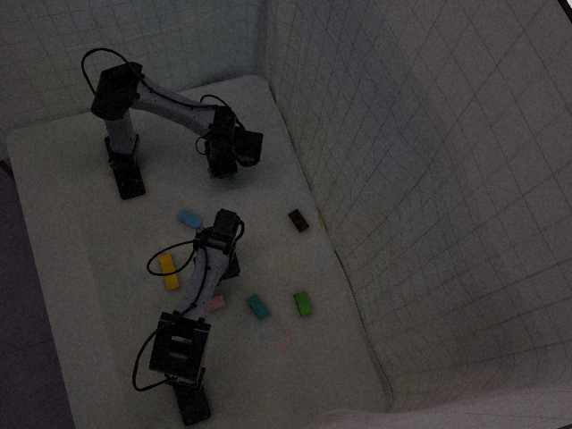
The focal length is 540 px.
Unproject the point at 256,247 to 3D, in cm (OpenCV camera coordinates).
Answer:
(-8.3, 9.0, 148.5)

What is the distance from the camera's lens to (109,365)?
52.77 inches

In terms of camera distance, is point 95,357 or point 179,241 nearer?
point 95,357

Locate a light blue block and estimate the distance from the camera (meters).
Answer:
(192, 220), 1.478 meters

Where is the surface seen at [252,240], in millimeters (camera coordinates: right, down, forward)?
(-93, 73, 1490)

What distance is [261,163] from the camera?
1.573 m

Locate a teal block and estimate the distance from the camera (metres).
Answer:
(263,313), 1.413 metres

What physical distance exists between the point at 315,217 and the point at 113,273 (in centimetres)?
57.1

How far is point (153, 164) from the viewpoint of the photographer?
1.536 m

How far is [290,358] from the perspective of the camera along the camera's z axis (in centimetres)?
139.4

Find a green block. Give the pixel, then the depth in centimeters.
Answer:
(305, 307), 143.1 centimeters

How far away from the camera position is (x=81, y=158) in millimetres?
1518

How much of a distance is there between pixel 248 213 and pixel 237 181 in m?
0.101

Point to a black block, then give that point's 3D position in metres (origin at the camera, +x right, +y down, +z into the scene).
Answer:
(298, 220), at (0.034, 0.016, 1.512)

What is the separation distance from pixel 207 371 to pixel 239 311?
0.557 ft

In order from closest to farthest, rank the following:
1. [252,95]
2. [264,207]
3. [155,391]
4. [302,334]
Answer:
[155,391]
[302,334]
[264,207]
[252,95]

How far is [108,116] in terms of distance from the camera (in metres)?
1.170

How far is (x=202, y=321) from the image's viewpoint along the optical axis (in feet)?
3.176

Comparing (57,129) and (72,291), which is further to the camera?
(57,129)

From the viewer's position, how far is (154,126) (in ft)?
5.170

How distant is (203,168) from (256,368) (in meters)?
0.578
